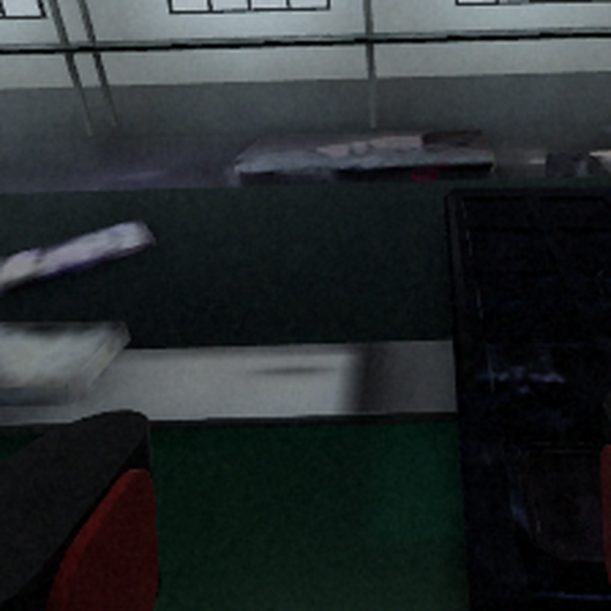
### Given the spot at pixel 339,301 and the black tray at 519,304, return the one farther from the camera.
It's the spot at pixel 339,301.

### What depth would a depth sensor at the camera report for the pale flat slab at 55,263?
Somewhere near 39.5 cm.

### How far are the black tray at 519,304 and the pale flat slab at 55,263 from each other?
Estimated: 35.3 cm.

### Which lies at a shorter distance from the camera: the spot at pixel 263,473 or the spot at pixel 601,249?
The spot at pixel 263,473 is closer.

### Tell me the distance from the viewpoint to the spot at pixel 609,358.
About 20.2 cm.

